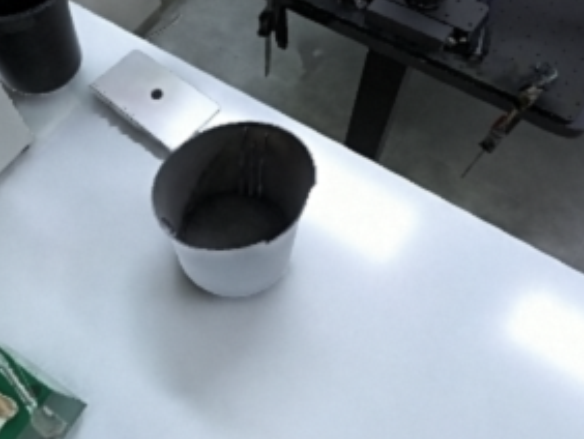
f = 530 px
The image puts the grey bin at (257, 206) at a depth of 69.4 cm.
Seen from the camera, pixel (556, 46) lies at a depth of 97.5 cm.
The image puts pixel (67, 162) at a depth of 71.4 cm.
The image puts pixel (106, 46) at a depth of 81.5 cm.
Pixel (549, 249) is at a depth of 167.7 cm.
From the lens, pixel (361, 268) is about 67.5 cm away.
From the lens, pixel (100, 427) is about 56.1 cm away.
